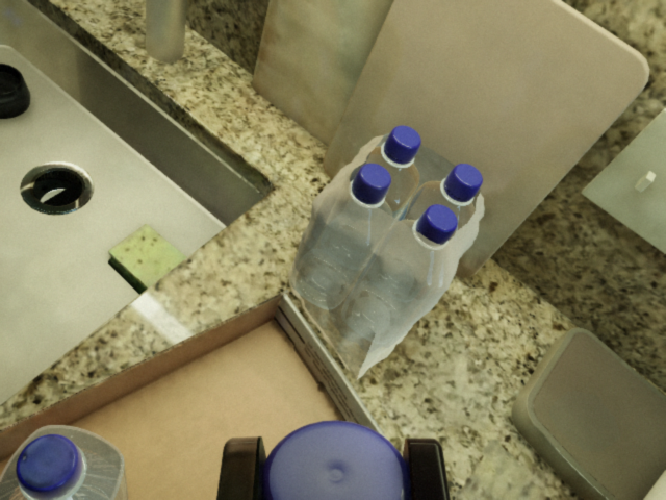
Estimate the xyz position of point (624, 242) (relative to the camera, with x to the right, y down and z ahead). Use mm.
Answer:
(296, -8, 567)

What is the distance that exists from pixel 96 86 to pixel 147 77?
0.120 metres

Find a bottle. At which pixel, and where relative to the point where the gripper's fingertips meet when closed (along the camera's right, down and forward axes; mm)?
[446, 222], offset (92, -64, 338)

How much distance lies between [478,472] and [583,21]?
410 millimetres

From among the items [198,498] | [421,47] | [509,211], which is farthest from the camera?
[509,211]

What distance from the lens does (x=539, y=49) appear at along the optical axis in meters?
0.477

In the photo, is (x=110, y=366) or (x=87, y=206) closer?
(x=110, y=366)

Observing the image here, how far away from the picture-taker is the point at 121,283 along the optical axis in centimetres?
68.9

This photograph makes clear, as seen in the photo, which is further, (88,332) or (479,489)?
(88,332)

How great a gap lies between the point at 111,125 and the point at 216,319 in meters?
0.414

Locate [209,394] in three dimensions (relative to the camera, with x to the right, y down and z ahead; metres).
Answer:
(-0.111, 0.129, 0.501)

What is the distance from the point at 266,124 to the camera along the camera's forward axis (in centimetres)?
70.9

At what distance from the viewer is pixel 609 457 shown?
54.6 cm

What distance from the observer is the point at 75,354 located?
491 millimetres

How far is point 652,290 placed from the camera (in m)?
0.580

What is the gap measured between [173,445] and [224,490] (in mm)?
409

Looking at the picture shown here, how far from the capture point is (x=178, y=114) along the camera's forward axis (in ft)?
2.287

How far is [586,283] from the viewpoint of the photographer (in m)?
0.625
